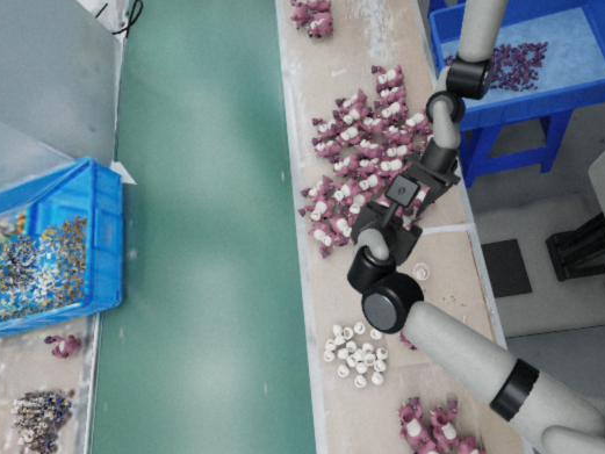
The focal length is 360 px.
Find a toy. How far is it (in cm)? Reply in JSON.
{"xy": [350, 119], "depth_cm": 95.2}
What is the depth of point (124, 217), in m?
1.077
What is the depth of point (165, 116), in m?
1.158
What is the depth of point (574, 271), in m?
1.180
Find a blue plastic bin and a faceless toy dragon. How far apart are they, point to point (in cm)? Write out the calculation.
Blue plastic bin: at (63, 235), depth: about 108.3 cm
Faceless toy dragon: at (441, 424), depth: about 72.3 cm
Offset in the image plane: about 111.0 cm
Depth offset = 108.3 - 72.3 = 36.0 cm
Distance = sqrt(offset in the image plane^2 + depth offset^2) = sqrt(111.0^2 + 36.0^2) = 116.7 cm
